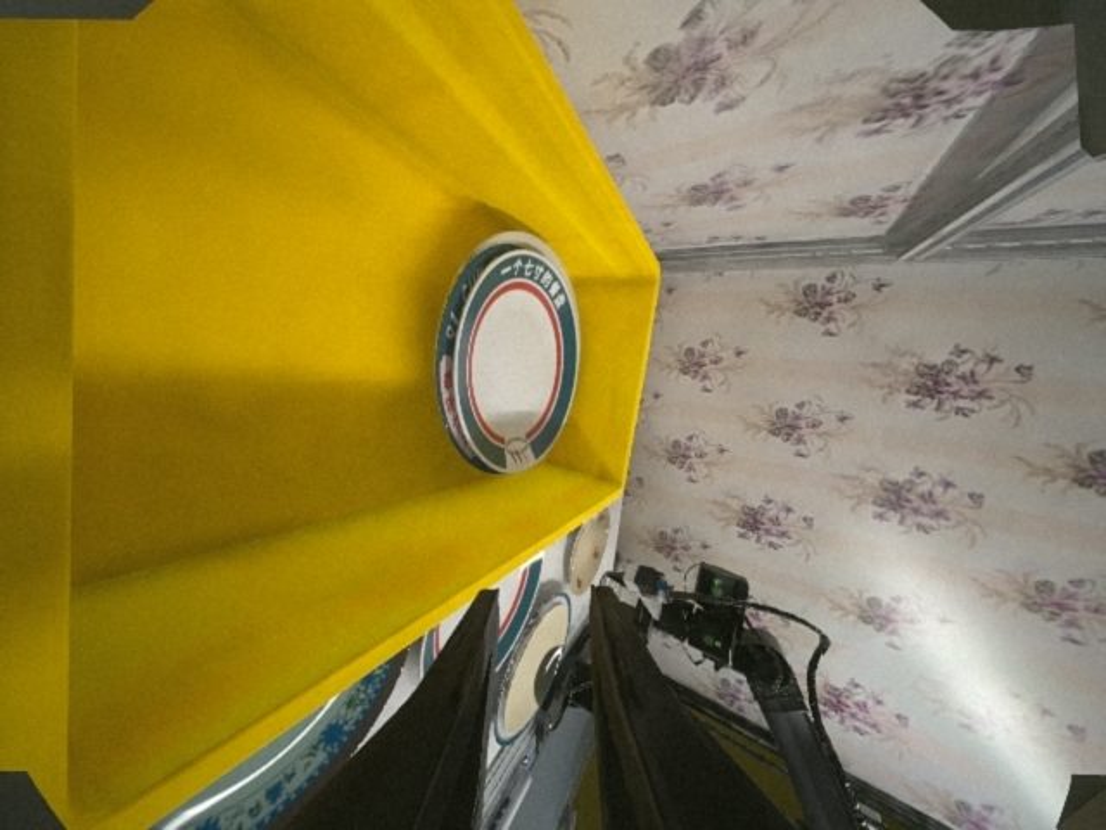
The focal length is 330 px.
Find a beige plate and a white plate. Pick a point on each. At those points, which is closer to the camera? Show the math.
Beige plate: at (590, 531), depth ≈ 58.6 cm
White plate: at (514, 343), depth ≈ 28.3 cm
Depths: 28.3 < 58.6
Closer: white plate
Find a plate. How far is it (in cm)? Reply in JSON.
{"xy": [508, 237], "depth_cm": 24.3}
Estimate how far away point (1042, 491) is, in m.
0.512
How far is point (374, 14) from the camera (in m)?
0.122
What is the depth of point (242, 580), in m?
0.137
